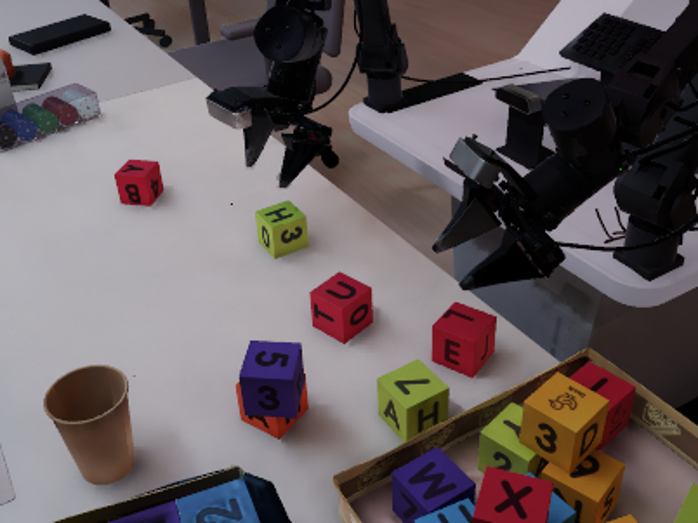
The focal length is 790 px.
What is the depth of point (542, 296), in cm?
129.6
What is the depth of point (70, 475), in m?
0.756
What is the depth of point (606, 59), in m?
1.397
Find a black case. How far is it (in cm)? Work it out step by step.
Pixel: (26, 44)
Endpoints: (16, 47), (105, 20)
Size in the image = sqrt((105 - 16)**2 + (47 - 20)**2) = 93 px
Actual size ~ 21.8 cm
Distance = focal length * actual size / size in the image = 790 * 21.8 / 93 = 185.2 cm
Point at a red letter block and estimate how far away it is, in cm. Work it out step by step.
Pixel: (141, 174)
Endpoints: (116, 183), (163, 183)
Size in the image = 163 - 116 = 47 px
Actual size ~ 7.0 cm
Distance = focal length * actual size / size in the image = 790 * 7.0 / 47 = 117.7 cm
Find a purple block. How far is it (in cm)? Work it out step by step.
Pixel: (263, 384)
Endpoints: (269, 416), (273, 342)
Size in the image = sqrt((273 - 269)**2 + (416 - 342)**2) = 74 px
Actual size ~ 6.9 cm
Distance = focal length * actual size / size in the image = 790 * 6.9 / 74 = 73.7 cm
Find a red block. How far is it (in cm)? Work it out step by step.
Pixel: (473, 336)
Endpoints: (450, 369), (475, 309)
Size in the image = sqrt((475 - 450)**2 + (369 - 309)**2) = 65 px
Actual size ~ 6.9 cm
Distance = focal length * actual size / size in the image = 790 * 6.9 / 65 = 83.9 cm
